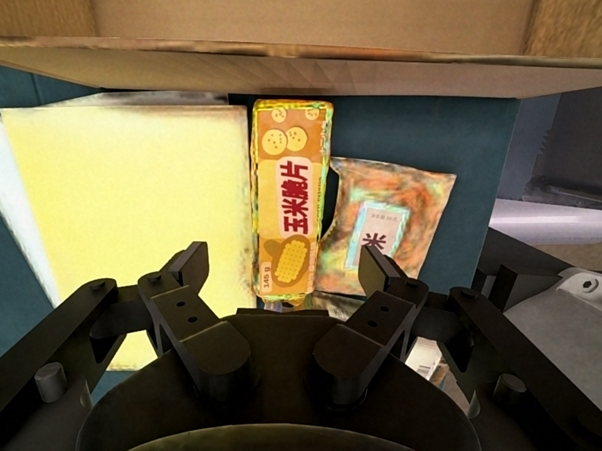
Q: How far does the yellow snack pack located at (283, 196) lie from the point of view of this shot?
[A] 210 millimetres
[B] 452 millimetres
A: [A]
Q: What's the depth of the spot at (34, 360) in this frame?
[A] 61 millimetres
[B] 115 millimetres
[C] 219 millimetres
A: [A]
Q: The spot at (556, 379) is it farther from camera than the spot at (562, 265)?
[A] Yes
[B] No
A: [B]
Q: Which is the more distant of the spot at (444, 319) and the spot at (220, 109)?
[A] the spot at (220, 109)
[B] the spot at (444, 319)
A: [A]
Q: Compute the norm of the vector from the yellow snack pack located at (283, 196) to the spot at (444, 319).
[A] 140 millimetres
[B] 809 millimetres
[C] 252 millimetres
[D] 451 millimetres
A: [A]
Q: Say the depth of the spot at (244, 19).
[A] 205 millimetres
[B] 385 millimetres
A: [A]
